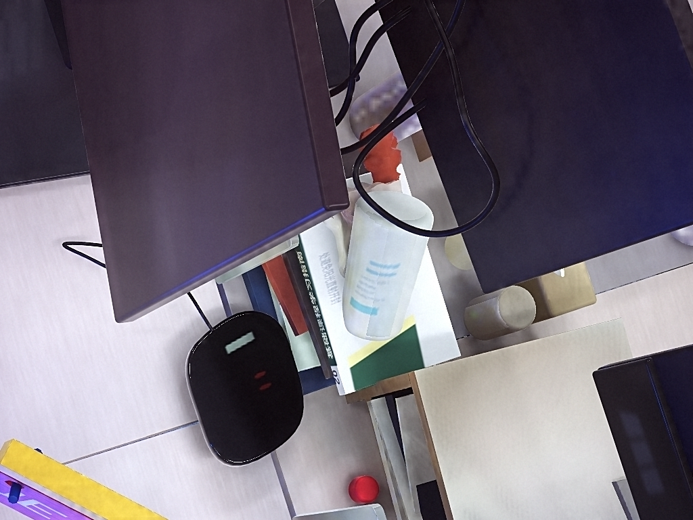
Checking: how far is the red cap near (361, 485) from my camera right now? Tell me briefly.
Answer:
Looks like 4.5 ft.
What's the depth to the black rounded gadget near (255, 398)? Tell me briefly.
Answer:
Approximately 4.4 ft.
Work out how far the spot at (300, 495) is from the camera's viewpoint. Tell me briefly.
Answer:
Maybe 4.5 ft.
